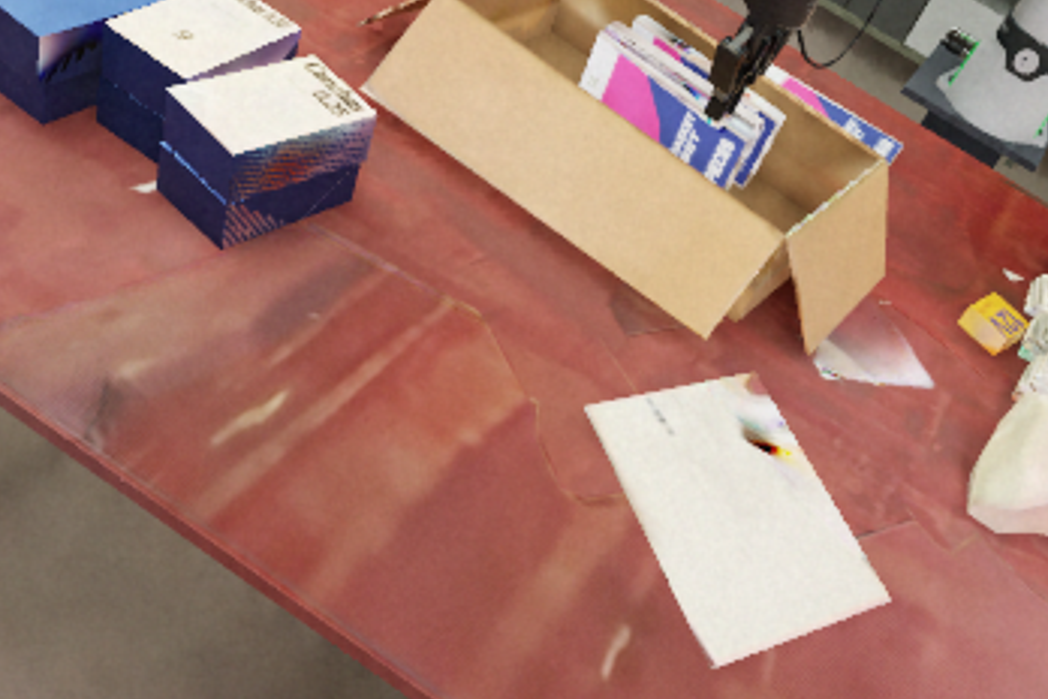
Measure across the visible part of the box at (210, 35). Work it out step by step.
Actual size ≈ 16.8 cm
Edges: (111, 81), (271, 7)
Apparent size = √((271 − 111)² + (81 − 7)²) = 176 px
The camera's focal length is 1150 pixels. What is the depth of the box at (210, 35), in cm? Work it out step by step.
Distance = focal length × actual size / apparent size = 1150 × 16.8 / 176 = 109.8 cm
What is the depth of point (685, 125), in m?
1.289
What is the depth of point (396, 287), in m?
1.068
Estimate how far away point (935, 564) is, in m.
1.068
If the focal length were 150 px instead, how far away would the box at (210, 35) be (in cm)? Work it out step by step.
Distance = focal length × actual size / apparent size = 150 × 16.8 / 176 = 14.3 cm
